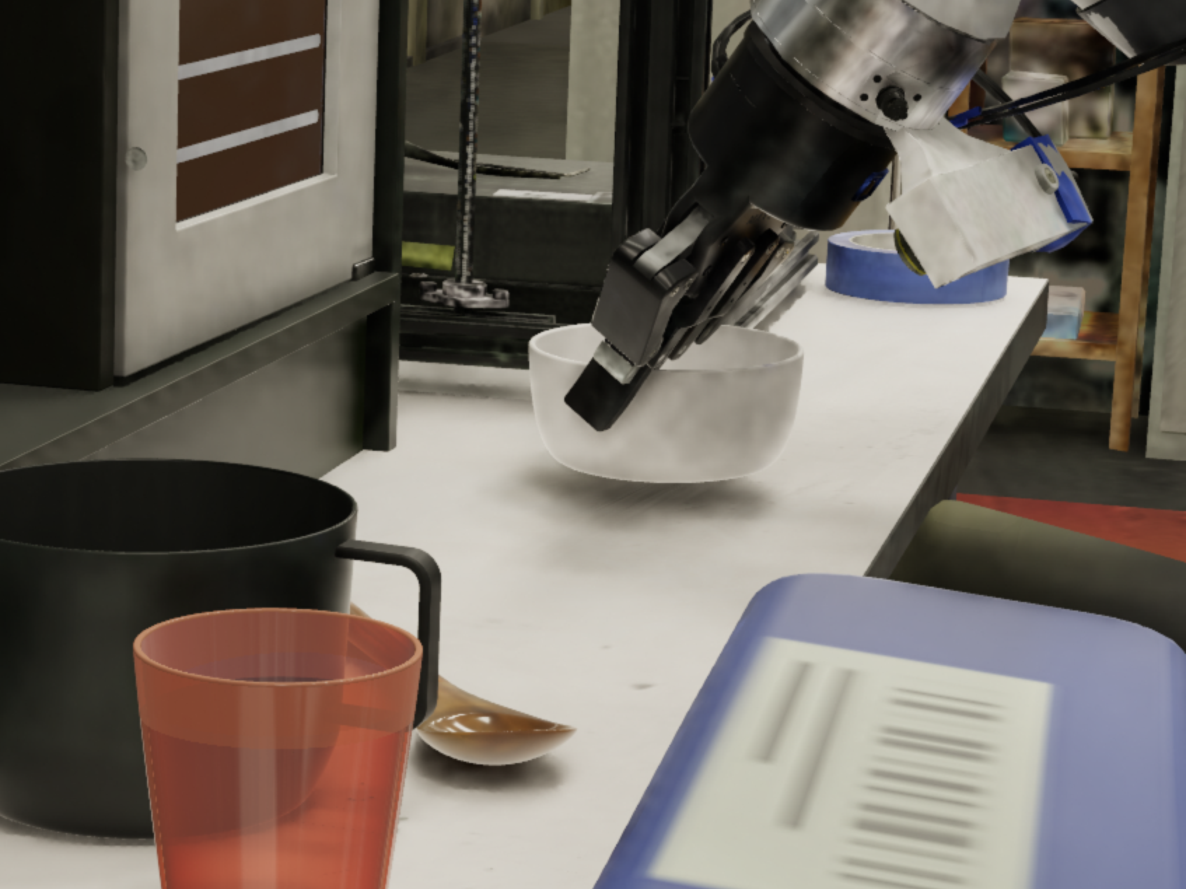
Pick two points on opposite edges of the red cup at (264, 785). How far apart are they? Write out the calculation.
True size ≈ 6.6 cm
Opposite edges: (148, 785), (404, 785)
Apparent size = 404 - 148 = 256 px
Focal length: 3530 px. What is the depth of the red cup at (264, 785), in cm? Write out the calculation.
Depth = focal length · true size / apparent size = 3530 · 6.6 / 256 = 91.0 cm
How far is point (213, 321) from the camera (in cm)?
135.2
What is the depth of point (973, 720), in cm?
59.5
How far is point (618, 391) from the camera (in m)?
1.427
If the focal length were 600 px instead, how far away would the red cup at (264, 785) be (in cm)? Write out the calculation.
Depth = focal length · true size / apparent size = 600 · 6.6 / 256 = 15.5 cm
